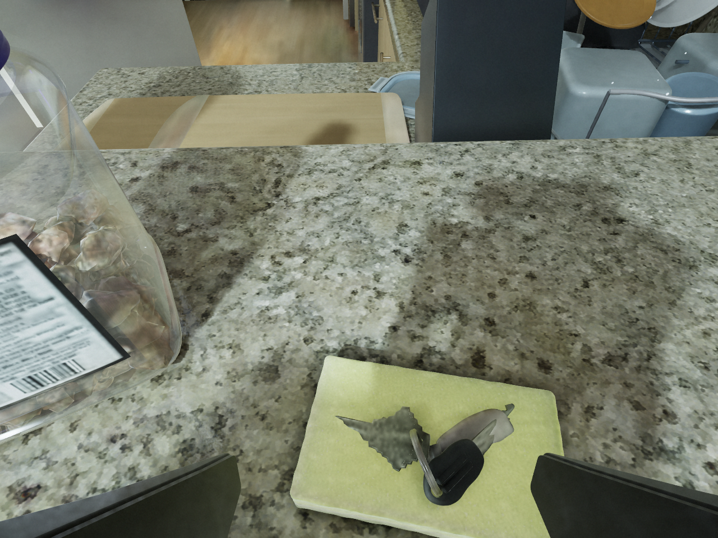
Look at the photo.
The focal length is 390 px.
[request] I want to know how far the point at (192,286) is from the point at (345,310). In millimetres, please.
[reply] roughly 104 mm
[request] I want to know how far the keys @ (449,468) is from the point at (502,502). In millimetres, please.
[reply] roughly 25 mm
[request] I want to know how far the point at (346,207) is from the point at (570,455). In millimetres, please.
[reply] roughly 218 mm
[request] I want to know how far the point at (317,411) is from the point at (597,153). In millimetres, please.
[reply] roughly 340 mm
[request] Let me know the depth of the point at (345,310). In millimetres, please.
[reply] roughly 249 mm
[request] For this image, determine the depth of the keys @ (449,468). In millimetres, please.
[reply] roughly 166 mm
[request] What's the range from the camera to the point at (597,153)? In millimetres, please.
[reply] roughly 359 mm
